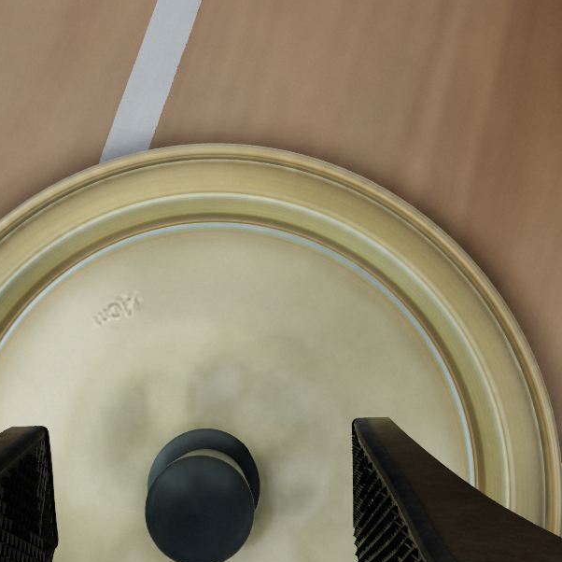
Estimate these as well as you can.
Q: Alignment to pixel (118, 551), two components please: lateral and vertical.
A: Left by 2.6 cm, down by 4.6 cm.
Q: How far ahead of the fingertips is pixel (174, 478), measured along the gripper's pointing direction?
A: ~2.7 cm.
Q: sideways + vertical offset from gripper axis to pixel (304, 542)
A: Right by 1.9 cm, down by 4.3 cm.
Q: How far forward of the tool tip is pixel (304, 542), along the tool axis?
A: ~4.1 cm.
Q: Need to align with pixel (174, 478): what's my horizontal and vertical correction?
A: Left by 1.0 cm, down by 1.7 cm.
Q: How far in front of the end effector tip, along its axis, is pixel (118, 551)?
A: ~4.2 cm.
